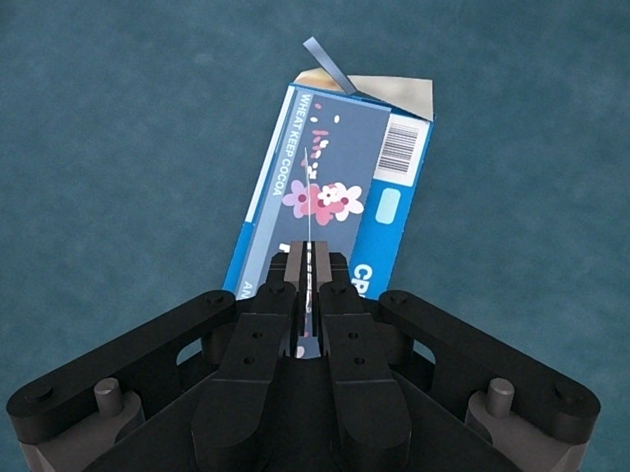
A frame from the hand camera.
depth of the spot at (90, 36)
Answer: 33.2 centimeters.
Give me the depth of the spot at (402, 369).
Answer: 12.2 centimeters.
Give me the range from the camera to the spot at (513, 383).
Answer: 8.9 centimeters.
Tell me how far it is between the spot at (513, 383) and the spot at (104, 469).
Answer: 8.3 centimeters.
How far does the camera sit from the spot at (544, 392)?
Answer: 8.7 centimeters.
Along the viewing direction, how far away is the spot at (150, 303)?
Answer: 29.7 centimeters.
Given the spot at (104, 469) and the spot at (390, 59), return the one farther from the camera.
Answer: The spot at (390, 59).
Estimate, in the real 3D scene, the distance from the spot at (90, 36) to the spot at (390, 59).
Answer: 24.6 centimeters.
